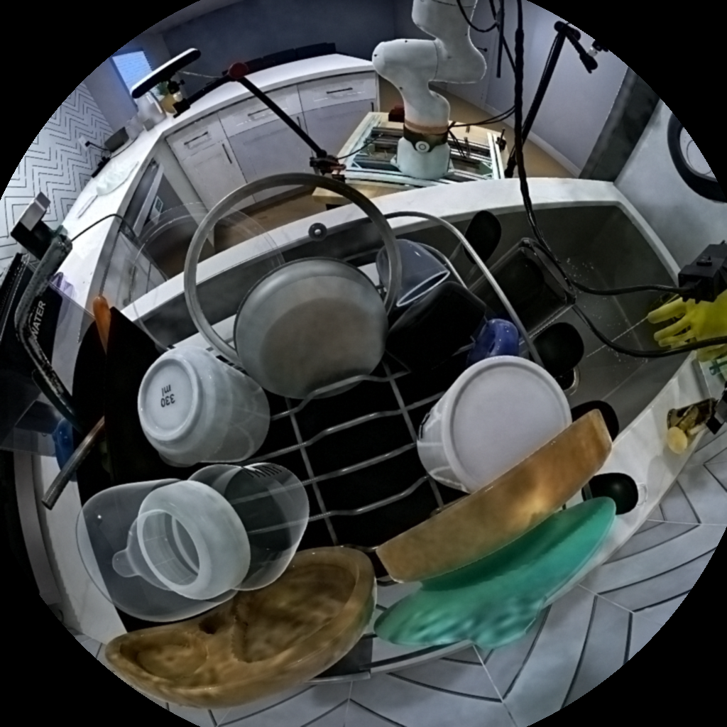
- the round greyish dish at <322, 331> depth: 18 cm
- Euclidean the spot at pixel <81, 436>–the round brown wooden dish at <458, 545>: 26 cm
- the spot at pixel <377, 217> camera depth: 18 cm
